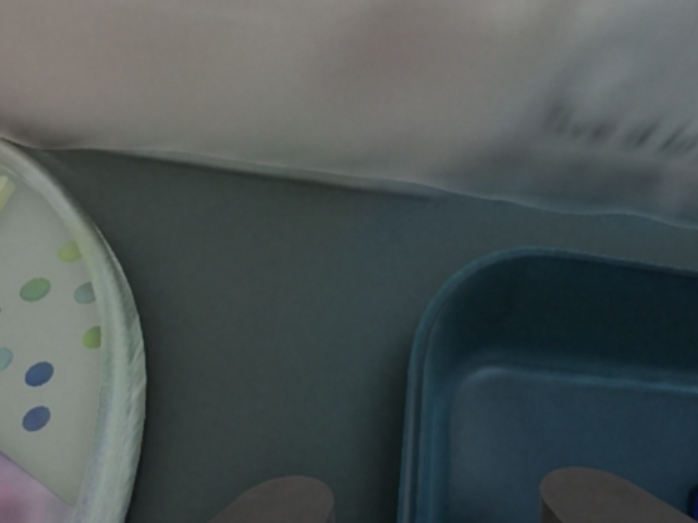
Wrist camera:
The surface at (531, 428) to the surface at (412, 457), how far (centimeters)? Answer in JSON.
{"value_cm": 7.6}
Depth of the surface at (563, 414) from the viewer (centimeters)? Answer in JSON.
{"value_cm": 15.1}
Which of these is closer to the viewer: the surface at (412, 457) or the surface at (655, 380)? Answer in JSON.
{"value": "surface at (412, 457)"}
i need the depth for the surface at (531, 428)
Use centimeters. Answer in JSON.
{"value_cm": 14.8}
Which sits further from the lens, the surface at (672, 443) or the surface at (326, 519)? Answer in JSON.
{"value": "surface at (672, 443)"}
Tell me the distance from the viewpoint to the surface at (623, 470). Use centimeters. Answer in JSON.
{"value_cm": 14.2}
